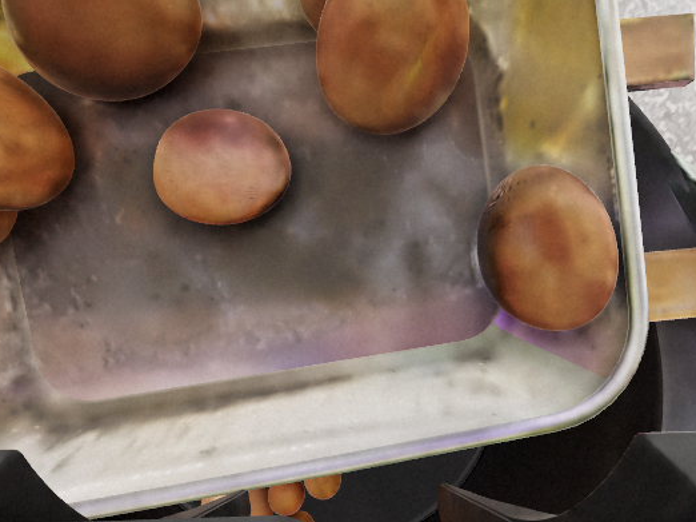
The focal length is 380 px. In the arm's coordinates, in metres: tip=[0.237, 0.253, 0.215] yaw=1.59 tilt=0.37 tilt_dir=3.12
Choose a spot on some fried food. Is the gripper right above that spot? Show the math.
Fried food: pixel (192, 171)
Spot straight below the gripper: (341, 360)
Gap right in the image ≈ -0.076 m
Gap up in the image ≈ 0.141 m
Image right, in the arm's axes = (cos(yaw), sin(yaw)) = (cos(1.59), sin(1.59)) = (-0.019, 1.000)
Image up, in the arm's axes = (-sin(yaw), cos(yaw)) = (-1.000, -0.019)
Move = gap right * image right + gap up * image up = -0.076 * (-0.019, 1.000) + 0.141 * (-1.000, -0.019) = (-0.140, -0.079) m
Target = tip + move = (0.237, 0.253) + (-0.140, -0.079) = (0.097, 0.174) m
Length of the move = sqrt((-0.140)^2 + (-0.079)^2) = 0.161 m
Lined up (within 0.02 m)? 0.161 >= 0.02, so no
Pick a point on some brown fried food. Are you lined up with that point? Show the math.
Brown fried food: pixel (79, 11)
Spot straight below the gripper: (341, 360)
Gap right in the image ≈ -0.112 m
Gap up in the image ≈ 0.202 m
Image right, in the arm's axes = (cos(yaw), sin(yaw)) = (cos(1.59), sin(1.59)) = (-0.019, 1.000)
Image up, in the arm's axes = (-sin(yaw), cos(yaw)) = (-1.000, -0.019)
Move = gap right * image right + gap up * image up = -0.112 * (-0.019, 1.000) + 0.202 * (-1.000, -0.019) = (-0.200, -0.116) m
Target = tip + move = (0.237, 0.253) + (-0.200, -0.116) = (0.037, 0.137) m
Length of the move = sqrt((-0.200)^2 + (-0.116)^2) = 0.231 m
Lined up (within 0.02 m)? 0.231 >= 0.02, so no
